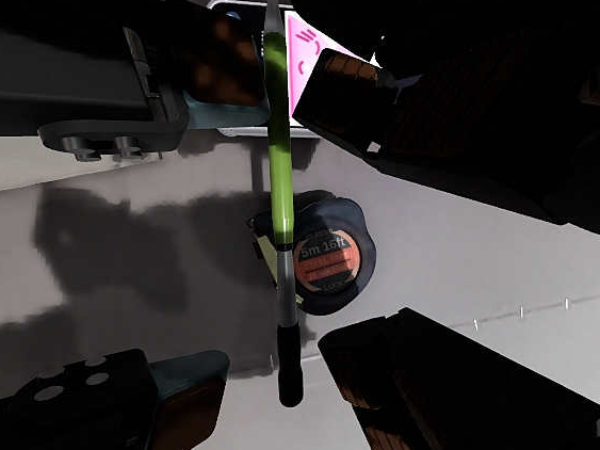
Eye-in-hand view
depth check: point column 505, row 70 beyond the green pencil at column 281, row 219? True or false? False.
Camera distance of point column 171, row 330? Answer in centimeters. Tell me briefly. Point column 171, row 330 sits 14.8 centimeters from the camera.
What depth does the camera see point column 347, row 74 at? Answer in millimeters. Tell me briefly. The depth of point column 347, row 74 is 51 millimeters.
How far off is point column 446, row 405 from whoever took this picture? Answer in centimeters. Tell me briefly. Point column 446, row 405 appears at a camera distance of 3.1 centimeters.
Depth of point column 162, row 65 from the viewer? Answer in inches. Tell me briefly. The z-distance from the camera to point column 162, row 65 is 1.7 inches.
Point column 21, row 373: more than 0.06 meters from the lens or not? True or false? True.
